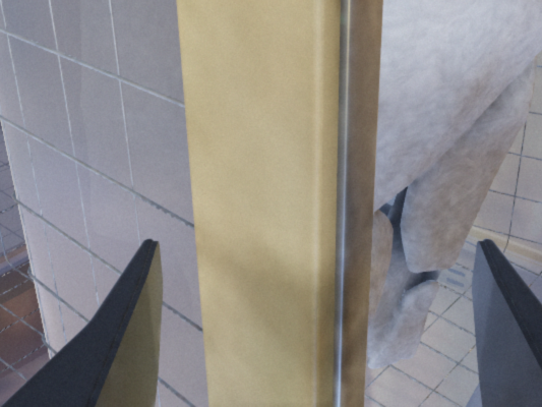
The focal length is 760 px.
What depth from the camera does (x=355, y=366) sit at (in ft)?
0.543

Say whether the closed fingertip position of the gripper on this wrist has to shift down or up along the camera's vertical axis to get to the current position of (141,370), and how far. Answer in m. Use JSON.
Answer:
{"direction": "down", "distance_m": 0.018}

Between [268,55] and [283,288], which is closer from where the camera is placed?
[268,55]

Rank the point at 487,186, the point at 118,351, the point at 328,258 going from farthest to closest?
1. the point at 487,186
2. the point at 328,258
3. the point at 118,351

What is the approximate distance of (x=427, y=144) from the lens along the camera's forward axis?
0.986 ft

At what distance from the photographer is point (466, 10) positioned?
0.893 ft

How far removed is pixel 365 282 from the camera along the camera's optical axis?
157 millimetres

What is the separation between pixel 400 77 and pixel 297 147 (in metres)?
0.154

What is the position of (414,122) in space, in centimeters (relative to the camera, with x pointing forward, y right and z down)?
(29.1, 5.5, -3.1)

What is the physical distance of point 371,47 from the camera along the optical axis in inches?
5.20

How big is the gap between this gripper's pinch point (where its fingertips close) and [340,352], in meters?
0.020

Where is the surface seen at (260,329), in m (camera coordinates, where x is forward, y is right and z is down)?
(0.165, -0.002, 0.027)

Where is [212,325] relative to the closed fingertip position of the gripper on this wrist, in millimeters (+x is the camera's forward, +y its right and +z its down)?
(21, -23, 16)

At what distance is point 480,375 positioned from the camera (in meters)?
0.150

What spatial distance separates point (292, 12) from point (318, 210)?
0.036m

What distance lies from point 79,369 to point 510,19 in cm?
22.1

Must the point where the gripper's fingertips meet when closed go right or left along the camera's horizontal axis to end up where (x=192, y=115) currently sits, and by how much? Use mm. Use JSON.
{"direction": "left", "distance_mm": 25}

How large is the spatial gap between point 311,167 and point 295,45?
0.022 meters

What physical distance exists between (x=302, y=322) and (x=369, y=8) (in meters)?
0.064

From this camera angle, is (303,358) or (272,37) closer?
(272,37)

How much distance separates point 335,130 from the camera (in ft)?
0.447

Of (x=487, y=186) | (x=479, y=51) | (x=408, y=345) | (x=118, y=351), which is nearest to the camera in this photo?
(x=118, y=351)

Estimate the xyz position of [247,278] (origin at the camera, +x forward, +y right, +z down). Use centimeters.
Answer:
(16.1, -0.5, 1.6)

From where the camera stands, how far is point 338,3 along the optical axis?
125 millimetres

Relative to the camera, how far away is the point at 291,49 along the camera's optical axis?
0.129m

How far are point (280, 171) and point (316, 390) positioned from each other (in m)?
0.050

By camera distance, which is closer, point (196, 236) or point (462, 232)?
point (196, 236)
